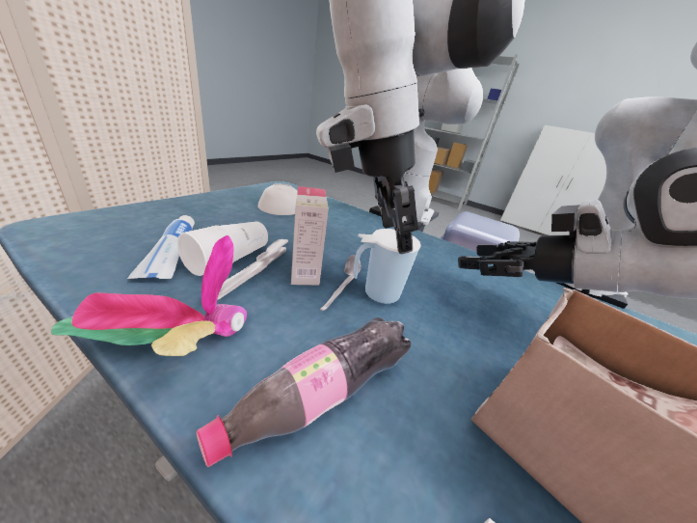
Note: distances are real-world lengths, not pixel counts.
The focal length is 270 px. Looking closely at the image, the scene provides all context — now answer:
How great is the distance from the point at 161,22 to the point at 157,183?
1.736 feet

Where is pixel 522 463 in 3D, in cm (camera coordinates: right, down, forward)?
(17.7, 20.5, 26.8)

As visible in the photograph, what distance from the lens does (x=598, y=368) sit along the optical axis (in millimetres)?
289

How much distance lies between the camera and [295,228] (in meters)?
0.423

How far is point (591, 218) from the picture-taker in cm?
35.5

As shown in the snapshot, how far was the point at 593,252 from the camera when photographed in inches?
14.05

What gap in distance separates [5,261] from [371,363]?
100.2 centimetres

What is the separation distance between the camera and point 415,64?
336 millimetres

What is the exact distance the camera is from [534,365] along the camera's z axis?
23.2 centimetres

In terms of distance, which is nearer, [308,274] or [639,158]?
[308,274]

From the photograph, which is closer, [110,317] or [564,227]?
[110,317]

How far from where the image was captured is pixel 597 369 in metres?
0.287

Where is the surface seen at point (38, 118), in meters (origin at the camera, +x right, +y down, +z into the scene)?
(-0.802, -0.370, 0.708)

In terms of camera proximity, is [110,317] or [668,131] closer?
[110,317]

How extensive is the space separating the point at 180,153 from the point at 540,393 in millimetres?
1341

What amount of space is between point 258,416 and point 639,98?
32.54 inches

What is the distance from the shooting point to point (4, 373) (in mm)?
751
